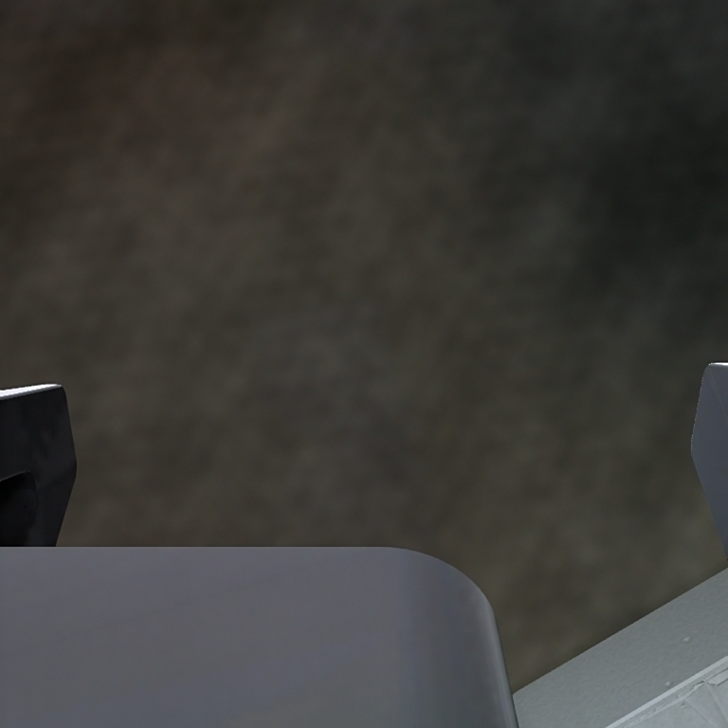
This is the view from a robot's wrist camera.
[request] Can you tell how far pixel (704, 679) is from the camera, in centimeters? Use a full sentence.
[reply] From the viewpoint of this photo, pixel (704, 679) is 72.2 cm away.
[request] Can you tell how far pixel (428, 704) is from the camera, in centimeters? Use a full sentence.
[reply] From the viewpoint of this photo, pixel (428, 704) is 3.2 cm away.
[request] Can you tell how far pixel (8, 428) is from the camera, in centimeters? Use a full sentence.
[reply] From the viewpoint of this photo, pixel (8, 428) is 10.0 cm away.
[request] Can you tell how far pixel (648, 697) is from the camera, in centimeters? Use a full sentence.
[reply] From the viewpoint of this photo, pixel (648, 697) is 73.2 cm away.
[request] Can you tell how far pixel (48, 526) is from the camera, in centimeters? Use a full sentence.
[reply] From the viewpoint of this photo, pixel (48, 526) is 11.3 cm away.
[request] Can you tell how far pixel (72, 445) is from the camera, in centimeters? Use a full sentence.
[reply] From the viewpoint of this photo, pixel (72, 445) is 12.2 cm away.
